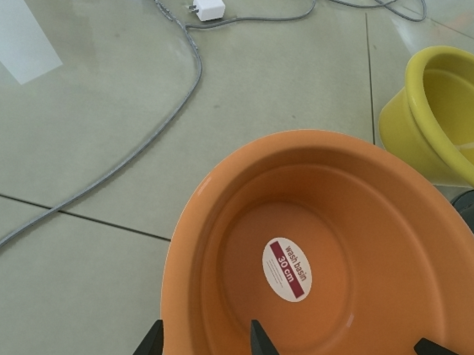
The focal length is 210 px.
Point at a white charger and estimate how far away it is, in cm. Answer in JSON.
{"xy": [206, 3], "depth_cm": 41.9}
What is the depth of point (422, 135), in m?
0.337
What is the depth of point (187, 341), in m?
0.148
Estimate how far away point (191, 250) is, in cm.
16.8
